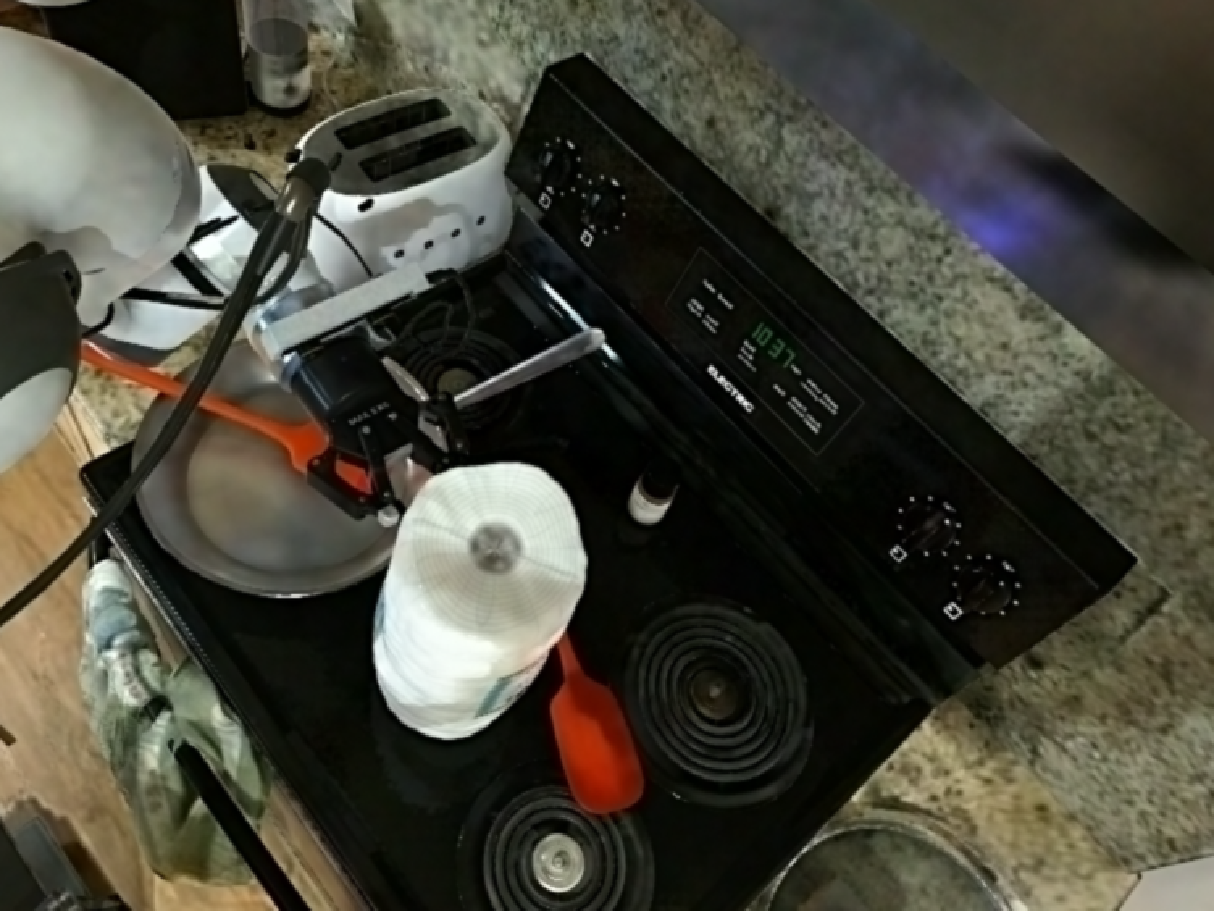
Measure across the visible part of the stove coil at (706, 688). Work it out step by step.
Actual size ≈ 17.1 cm
Endpoints: (672, 623), (753, 776)
Size in the image = √((753 - 672)² + (776 - 623)²) = 173 px
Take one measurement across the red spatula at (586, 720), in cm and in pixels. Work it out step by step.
Actual size ≈ 7.0 cm
Endpoints: (555, 731), (619, 710)
Size in the image = √((619 - 555)² + (731 - 710)²) = 67 px
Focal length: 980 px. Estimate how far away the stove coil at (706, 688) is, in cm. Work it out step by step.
Depth = focal length · actual size / size in the image = 980 · 17.1 / 173 = 96.9 cm
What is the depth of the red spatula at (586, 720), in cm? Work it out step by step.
Depth = focal length · actual size / size in the image = 980 · 7.0 / 67 = 102.4 cm
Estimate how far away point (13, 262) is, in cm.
39.0
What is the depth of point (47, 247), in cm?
43.7
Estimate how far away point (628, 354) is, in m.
1.176
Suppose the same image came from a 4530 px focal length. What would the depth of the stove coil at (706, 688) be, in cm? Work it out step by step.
Depth = focal length · actual size / size in the image = 4530 · 17.1 / 173 = 447.8 cm
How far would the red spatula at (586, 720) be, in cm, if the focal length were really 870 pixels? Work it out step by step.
Depth = focal length · actual size / size in the image = 870 · 7.0 / 67 = 90.9 cm
